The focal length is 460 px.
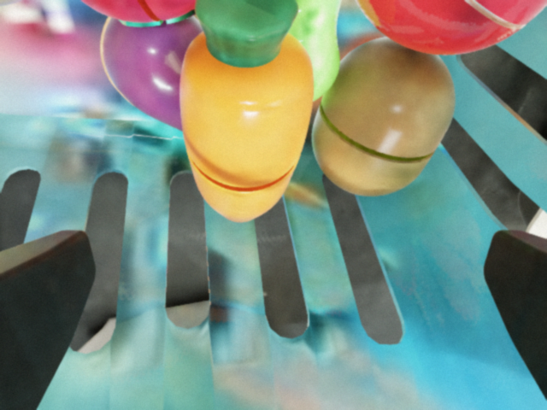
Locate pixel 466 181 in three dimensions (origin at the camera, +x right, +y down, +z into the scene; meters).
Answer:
(0.067, -0.008, 0.160)

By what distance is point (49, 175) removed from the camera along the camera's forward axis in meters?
0.166

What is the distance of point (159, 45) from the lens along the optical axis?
12.5cm

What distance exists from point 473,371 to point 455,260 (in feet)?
0.118

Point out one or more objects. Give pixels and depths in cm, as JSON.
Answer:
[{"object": "orange toy food", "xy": [249, 43], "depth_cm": 9.5}]

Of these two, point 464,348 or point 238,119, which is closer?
point 238,119

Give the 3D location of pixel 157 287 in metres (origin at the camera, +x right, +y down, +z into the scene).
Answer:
(-0.038, 0.027, 0.150)

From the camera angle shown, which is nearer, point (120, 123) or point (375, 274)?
point (120, 123)

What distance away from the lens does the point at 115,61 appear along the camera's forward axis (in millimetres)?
128

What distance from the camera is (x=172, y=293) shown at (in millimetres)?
262

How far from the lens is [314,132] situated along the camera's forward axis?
0.537ft

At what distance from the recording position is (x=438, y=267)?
0.161 metres

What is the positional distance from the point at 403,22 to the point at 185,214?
0.138 m

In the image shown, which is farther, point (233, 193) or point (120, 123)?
point (120, 123)

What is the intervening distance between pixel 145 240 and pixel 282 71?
83 mm

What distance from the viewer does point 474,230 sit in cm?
15.6

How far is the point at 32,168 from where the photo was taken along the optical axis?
168 mm
